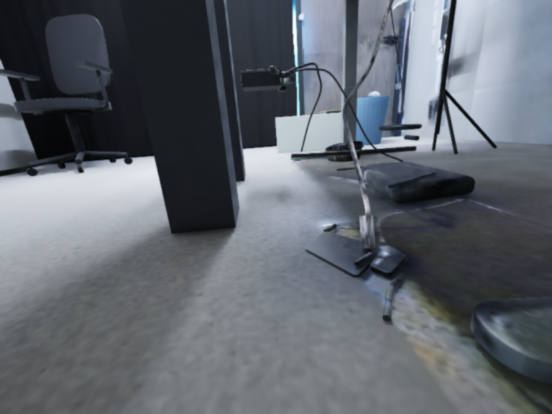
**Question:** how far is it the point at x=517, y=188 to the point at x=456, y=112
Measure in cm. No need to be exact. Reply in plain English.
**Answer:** In the real scene, the point at x=517, y=188 and the point at x=456, y=112 are separated by 170 cm, point to point.

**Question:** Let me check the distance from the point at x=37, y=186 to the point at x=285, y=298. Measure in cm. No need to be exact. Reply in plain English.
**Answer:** The estimated distance from the point at x=285, y=298 to the point at x=37, y=186 is 160 cm.

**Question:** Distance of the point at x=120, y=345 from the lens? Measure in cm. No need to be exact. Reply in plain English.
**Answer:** The distance between the lens and the point at x=120, y=345 is 26 cm.

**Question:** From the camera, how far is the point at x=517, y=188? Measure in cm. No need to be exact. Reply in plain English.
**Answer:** The point at x=517, y=188 lies at roughly 67 cm from the camera.

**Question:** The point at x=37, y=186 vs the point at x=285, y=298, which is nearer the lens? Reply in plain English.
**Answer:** Of the point at x=37, y=186 and the point at x=285, y=298, the camera is closer to the point at x=285, y=298.

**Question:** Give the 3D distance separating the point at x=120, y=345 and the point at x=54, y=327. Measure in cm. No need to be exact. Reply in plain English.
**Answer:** The straight-line distance between the point at x=120, y=345 and the point at x=54, y=327 is 10 cm.

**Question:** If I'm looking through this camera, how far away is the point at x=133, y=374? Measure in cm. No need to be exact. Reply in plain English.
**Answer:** Looking through the camera, the point at x=133, y=374 is about 23 cm away.

